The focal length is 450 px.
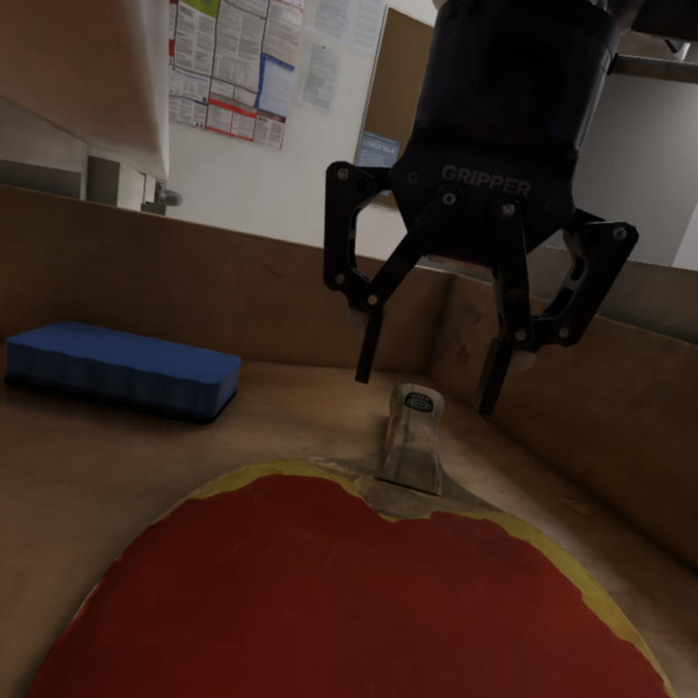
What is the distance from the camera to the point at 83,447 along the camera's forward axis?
185 millimetres

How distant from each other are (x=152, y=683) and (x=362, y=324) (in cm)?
16.4

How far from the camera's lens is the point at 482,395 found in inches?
8.88

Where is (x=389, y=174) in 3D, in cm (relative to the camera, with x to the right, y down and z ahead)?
(1.9, -8.1, 20.7)

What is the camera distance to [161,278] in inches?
11.43

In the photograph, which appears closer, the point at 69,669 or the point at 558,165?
the point at 69,669

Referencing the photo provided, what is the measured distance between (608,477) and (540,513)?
4.8 cm

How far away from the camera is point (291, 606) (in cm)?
11.7

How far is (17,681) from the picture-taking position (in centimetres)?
9.8

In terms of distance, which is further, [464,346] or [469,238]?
[464,346]

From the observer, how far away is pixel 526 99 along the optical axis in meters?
0.166

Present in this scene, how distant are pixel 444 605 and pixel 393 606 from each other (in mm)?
15

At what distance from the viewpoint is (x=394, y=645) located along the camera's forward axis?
0.112 metres

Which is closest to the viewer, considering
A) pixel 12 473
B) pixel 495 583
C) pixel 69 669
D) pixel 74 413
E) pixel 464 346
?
pixel 69 669

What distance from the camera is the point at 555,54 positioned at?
0.162 m

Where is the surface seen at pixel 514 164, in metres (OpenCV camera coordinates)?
(0.072, -0.080, 0.195)

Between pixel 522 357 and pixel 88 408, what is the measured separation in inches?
8.31
